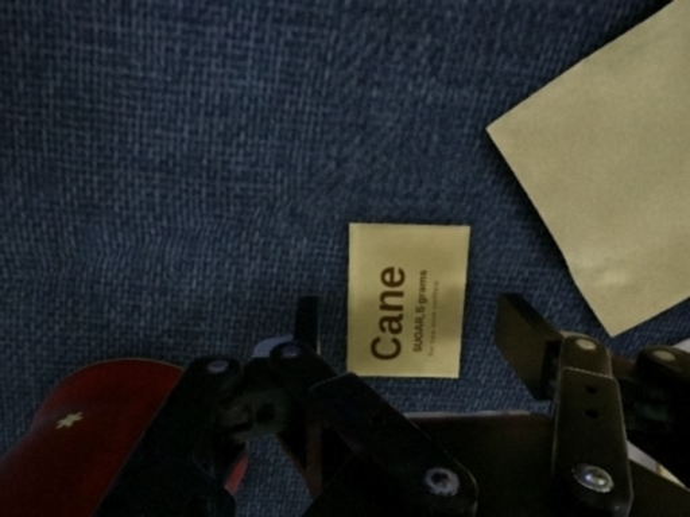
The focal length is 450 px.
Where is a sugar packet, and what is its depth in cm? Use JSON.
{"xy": [399, 290], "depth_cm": 17.7}
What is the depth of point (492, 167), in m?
0.166
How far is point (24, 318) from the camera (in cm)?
17.8
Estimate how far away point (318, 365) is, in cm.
11.4
